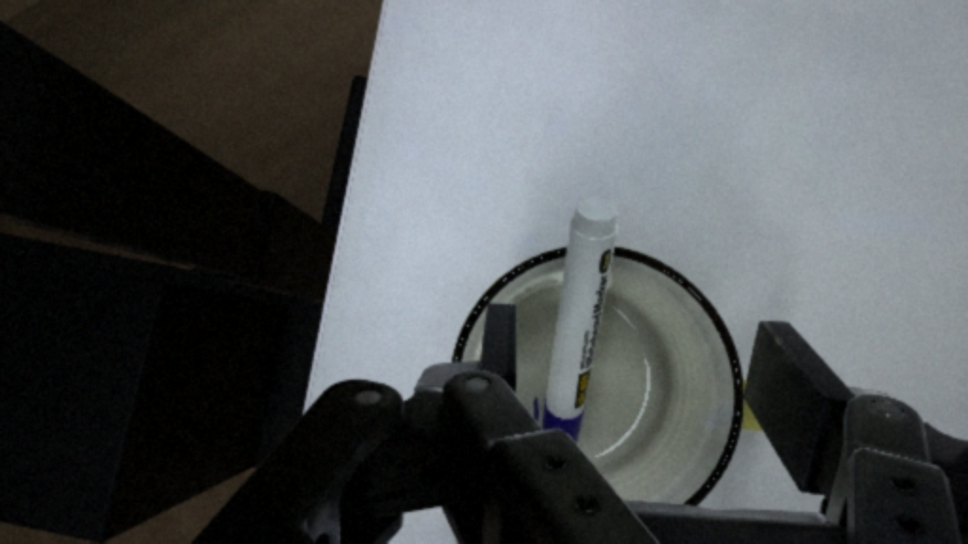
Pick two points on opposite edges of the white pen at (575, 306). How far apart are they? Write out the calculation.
Physical size ≈ 1.4 cm
Edge pixels: (559, 304), (602, 311)
Apparent size = √((602 − 559)² + (311 − 304)²) = 44 px
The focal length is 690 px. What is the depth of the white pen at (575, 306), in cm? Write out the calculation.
Distance from the camera = focal length × physical size ÷ apparent size = 690 × 1.4 ÷ 44 = 22.0 cm
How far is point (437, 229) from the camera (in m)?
0.321
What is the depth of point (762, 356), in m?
0.158
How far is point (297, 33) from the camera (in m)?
1.085
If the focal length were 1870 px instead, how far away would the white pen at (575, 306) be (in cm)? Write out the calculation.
Distance from the camera = focal length × physical size ÷ apparent size = 1870 × 1.4 ÷ 44 = 59.5 cm
